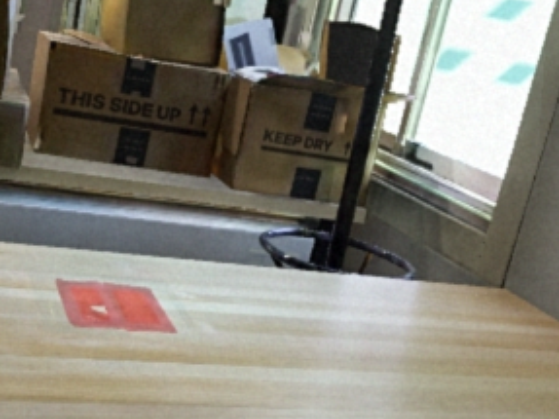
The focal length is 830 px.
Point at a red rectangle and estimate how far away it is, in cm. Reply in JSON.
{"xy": [162, 322], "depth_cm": 103.5}
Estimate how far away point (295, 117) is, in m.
1.944
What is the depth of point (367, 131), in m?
1.617
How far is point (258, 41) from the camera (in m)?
2.149
